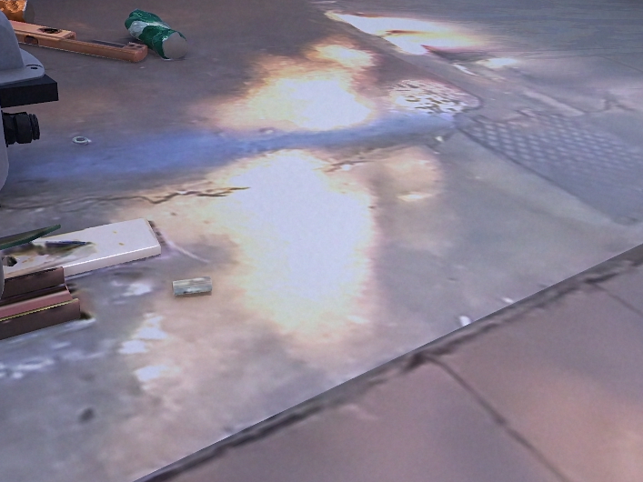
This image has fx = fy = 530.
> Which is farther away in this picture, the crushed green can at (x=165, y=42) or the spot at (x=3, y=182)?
The crushed green can at (x=165, y=42), it's more distant.
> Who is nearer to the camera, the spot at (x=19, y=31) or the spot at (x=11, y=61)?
The spot at (x=11, y=61) is nearer.
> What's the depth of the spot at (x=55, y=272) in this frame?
I'd estimate 51.6 centimeters.
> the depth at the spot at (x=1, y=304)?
Looks like 49.1 centimeters.
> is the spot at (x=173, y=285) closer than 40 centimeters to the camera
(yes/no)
no
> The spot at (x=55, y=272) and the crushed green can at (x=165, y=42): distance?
Around 77.4 centimeters.
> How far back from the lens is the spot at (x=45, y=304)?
Estimated at 50.1 centimeters.
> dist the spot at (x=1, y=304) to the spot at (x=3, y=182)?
Best guess: 39.9 centimeters.
